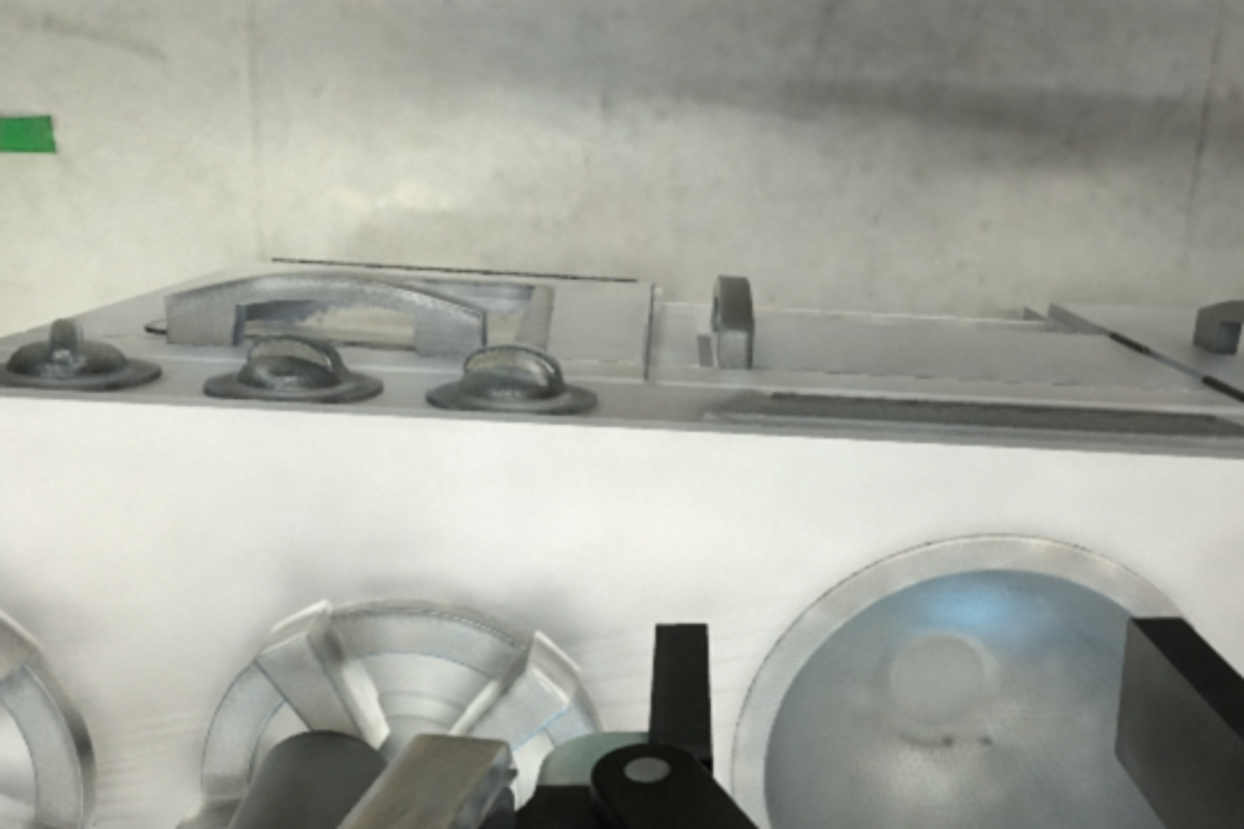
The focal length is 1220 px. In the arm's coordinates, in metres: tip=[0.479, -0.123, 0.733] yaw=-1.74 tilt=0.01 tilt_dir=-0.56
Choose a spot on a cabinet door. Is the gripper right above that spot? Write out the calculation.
Cabinet door: pixel (998, 359)
Going straight down, the gripper lands at: (728, 245)
Gap right in the image ≈ 0.111 m
Gap up in the image ≈ -0.028 m
Image right, in the arm's axes = (cos(yaw), sin(yaw)) = (cos(-1.74), sin(-1.74)) = (-0.168, -0.986)
Image up, in the arm's axes = (-sin(yaw), cos(yaw)) = (0.986, -0.168)
Move = gap right × image right + gap up × image up = 0.111 × (-0.168, -0.986) + (-0.028) × (0.986, -0.168) = (-0.046, -0.105) m
Goal = tip + move = (0.479, -0.123) + (-0.046, -0.105) = (0.433, -0.228) m
Length of the move = √((-0.046)² + (-0.105)²) = 0.115 m
Lined up (within 0.02 m)? 0.115 ≥ 0.02, so no
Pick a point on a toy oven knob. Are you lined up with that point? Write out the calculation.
Toy oven knob: pixel (282, 356)
Going straight down, the gripper lands at: (728, 245)
Gap right in the image ≈ -0.166 m
Gap up in the image ≈ 0.001 m
Image right, in the arm's axes = (cos(yaw), sin(yaw)) = (cos(-1.74), sin(-1.74)) = (-0.168, -0.986)
Image up, in the arm's axes = (-sin(yaw), cos(yaw)) = (0.986, -0.168)
Move = gap right × image right + gap up × image up = -0.166 × (-0.168, -0.986) + 0.001 × (0.986, -0.168) = (0.029, 0.164) m
Goal = tip + move = (0.479, -0.123) + (0.029, 0.164) = (0.508, 0.041) m
Length of the move = √(0.029² + 0.164²) = 0.167 m
Lined up (within 0.02 m)? 0.167 ≥ 0.02, so no
